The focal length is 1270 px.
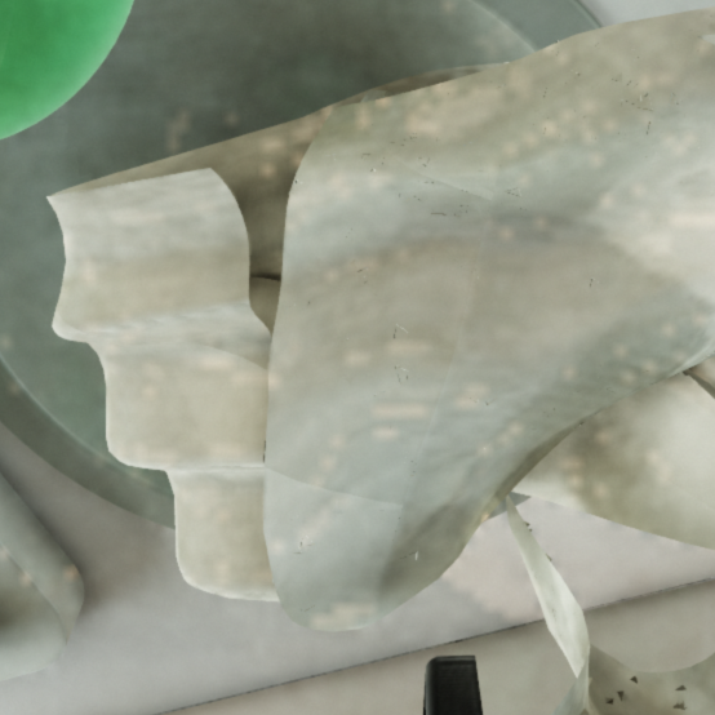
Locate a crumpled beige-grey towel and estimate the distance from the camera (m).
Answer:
(542, 245), 0.154 m

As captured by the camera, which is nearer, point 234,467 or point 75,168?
point 234,467

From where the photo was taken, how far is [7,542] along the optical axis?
31.0 centimetres

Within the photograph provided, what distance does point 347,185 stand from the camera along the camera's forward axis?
15.9 centimetres

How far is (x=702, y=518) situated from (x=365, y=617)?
0.048 m

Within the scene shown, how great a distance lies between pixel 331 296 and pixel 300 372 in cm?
1.1

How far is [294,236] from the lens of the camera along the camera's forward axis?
0.164 m

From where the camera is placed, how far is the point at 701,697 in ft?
0.603

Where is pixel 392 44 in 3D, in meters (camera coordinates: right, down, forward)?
(0.009, -0.074, 0.304)

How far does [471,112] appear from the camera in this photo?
15.5cm

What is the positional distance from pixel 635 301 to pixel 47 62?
101 millimetres

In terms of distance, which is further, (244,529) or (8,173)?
(8,173)

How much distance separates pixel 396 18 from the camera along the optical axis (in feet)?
0.972

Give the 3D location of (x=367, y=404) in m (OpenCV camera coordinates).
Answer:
(0.001, 0.006, 0.154)

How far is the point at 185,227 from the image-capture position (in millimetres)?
174

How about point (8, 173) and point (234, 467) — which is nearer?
point (234, 467)

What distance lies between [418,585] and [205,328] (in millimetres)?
46

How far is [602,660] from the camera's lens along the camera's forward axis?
188 mm
